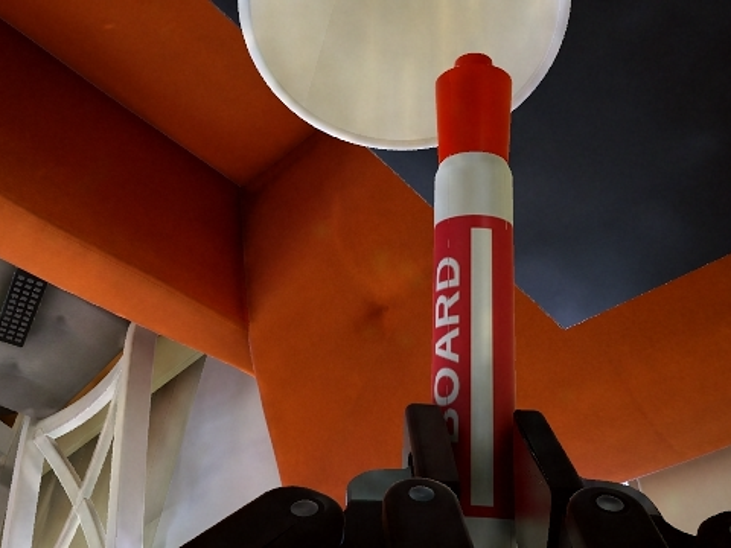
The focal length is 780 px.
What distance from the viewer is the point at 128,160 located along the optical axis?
2.873 ft

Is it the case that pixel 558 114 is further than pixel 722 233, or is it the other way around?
pixel 722 233

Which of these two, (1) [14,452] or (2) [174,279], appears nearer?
(2) [174,279]

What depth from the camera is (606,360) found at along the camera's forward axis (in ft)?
1.96

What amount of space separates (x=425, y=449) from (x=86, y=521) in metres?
1.05

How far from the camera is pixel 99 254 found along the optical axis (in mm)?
784

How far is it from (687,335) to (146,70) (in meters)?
0.62

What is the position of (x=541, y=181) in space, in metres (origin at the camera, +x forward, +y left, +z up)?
(0.389, -0.086, 0.045)

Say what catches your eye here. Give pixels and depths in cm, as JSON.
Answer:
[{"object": "remote control", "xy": [31, 296], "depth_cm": 104.4}]

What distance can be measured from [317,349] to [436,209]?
0.63 meters

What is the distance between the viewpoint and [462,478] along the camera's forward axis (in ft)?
0.51

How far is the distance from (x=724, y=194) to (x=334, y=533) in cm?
33.6

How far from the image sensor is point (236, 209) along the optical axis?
98.2 cm

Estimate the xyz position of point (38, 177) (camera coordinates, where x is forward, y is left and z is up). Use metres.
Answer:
(0.768, 0.325, 0.096)

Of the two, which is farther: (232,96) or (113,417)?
(113,417)

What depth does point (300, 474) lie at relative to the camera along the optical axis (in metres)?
0.78

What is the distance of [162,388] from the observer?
175.3 cm

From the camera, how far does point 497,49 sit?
0.810 ft
